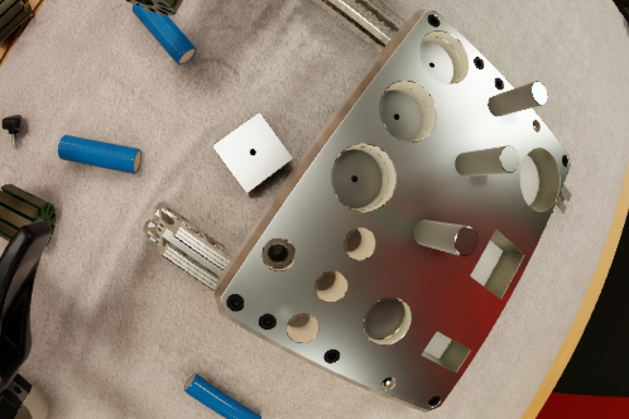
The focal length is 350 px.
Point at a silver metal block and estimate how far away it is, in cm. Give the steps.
Location: (248, 143)
Opposite edges: (235, 128), (270, 176)
Size in pixels = √((270 - 235)² + (176 - 128)²) = 59 px
True size ≈ 3.8 cm
Depth = focal length · true size / size in pixels = 350 · 3.8 / 59 = 22.5 cm
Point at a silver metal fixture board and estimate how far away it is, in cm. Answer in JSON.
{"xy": [380, 298], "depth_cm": 20.4}
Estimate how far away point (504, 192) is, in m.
0.234
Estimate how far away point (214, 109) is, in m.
0.237
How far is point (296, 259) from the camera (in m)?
0.189
